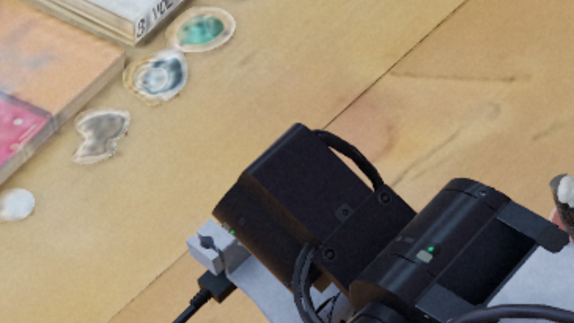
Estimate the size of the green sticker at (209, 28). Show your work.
Actual span ≈ 6.7 cm
Opposite edges: (166, 28), (234, 28)
Span in pixels = 234 - 166 = 68 px
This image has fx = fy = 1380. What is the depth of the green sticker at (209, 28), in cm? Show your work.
Depth = focal length × actual span / span in pixels = 1380 × 6.7 / 68 = 136.0 cm
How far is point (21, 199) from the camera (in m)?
1.200
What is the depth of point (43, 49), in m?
1.300
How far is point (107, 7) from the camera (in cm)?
130.6
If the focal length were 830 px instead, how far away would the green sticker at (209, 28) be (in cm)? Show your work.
Depth = focal length × actual span / span in pixels = 830 × 6.7 / 68 = 81.8 cm
